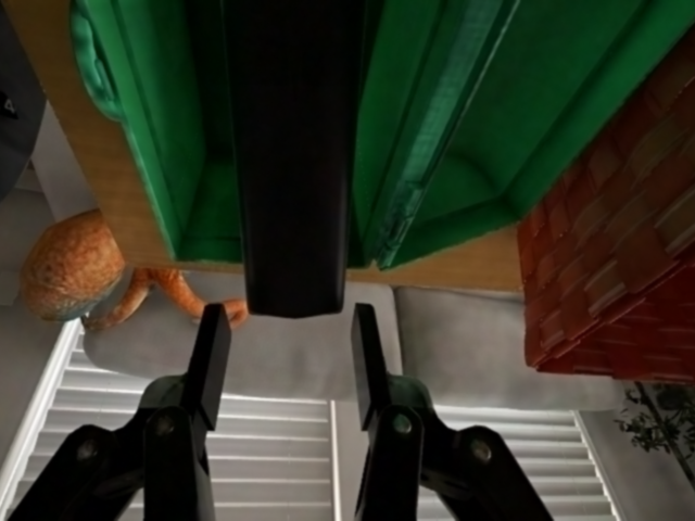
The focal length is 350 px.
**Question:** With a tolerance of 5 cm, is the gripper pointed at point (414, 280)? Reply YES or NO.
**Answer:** NO

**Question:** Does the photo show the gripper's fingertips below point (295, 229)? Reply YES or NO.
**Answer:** YES.

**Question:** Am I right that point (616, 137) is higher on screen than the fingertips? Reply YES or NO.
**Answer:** YES.

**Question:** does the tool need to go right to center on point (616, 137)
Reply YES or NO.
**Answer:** YES

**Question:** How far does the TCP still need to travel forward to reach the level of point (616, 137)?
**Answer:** Looks like 1.5 in.

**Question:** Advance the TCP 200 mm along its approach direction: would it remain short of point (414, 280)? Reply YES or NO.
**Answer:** NO

